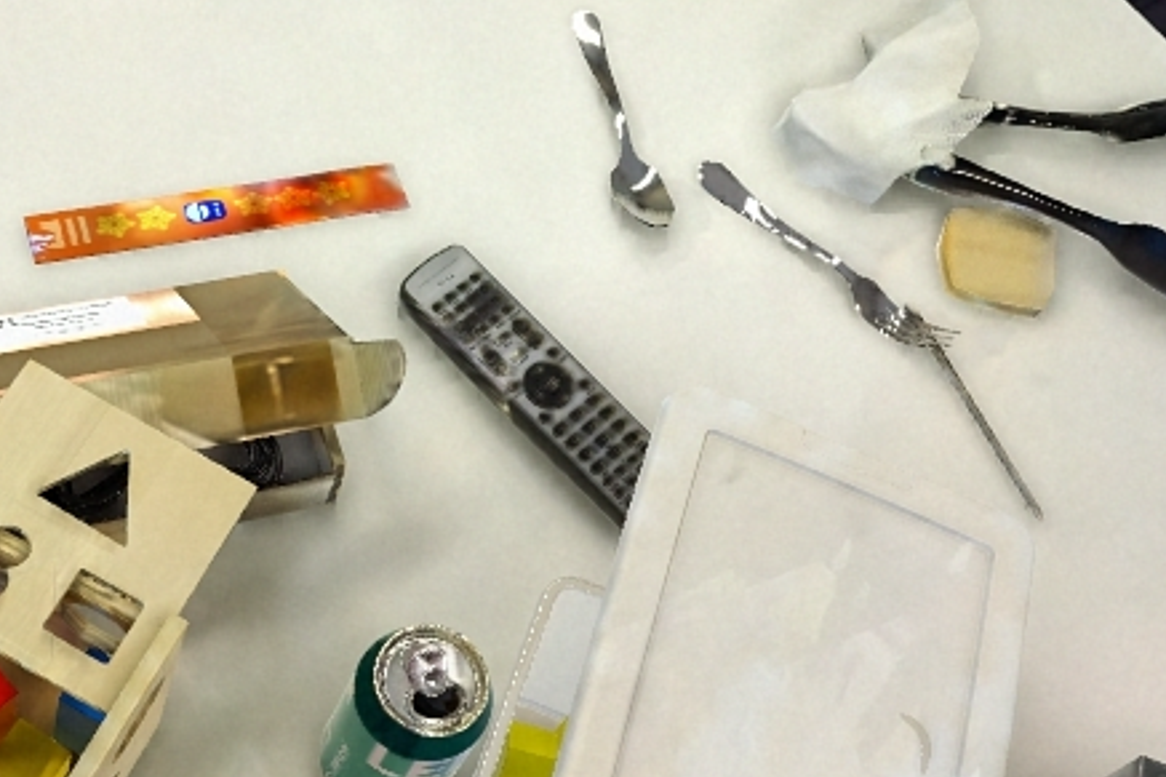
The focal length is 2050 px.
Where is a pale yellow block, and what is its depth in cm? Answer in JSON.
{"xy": [980, 246], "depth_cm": 123.8}
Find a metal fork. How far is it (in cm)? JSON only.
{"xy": [756, 209], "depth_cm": 123.4}
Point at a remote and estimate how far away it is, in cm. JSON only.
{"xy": [492, 343], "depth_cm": 113.8}
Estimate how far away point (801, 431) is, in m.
1.031
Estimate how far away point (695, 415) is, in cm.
102.0
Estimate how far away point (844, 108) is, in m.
1.243
